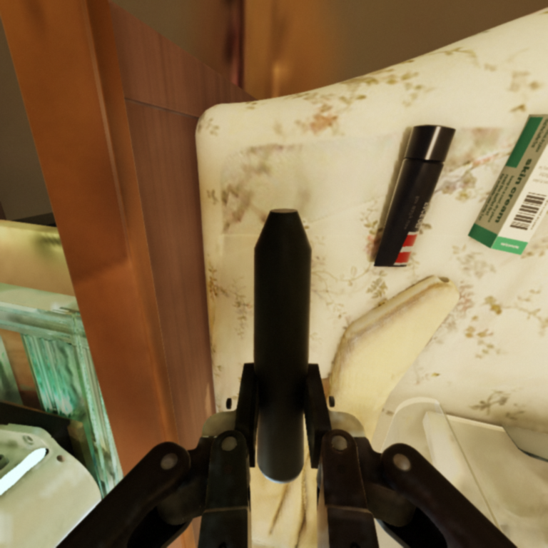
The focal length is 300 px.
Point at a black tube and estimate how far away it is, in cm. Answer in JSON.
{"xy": [412, 177], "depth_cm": 24.6}
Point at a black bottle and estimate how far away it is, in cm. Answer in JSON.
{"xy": [284, 387], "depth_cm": 12.5}
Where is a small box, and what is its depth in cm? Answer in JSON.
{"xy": [504, 216], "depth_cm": 24.3}
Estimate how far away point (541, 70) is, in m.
0.233
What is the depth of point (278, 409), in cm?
13.0
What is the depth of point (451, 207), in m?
0.275
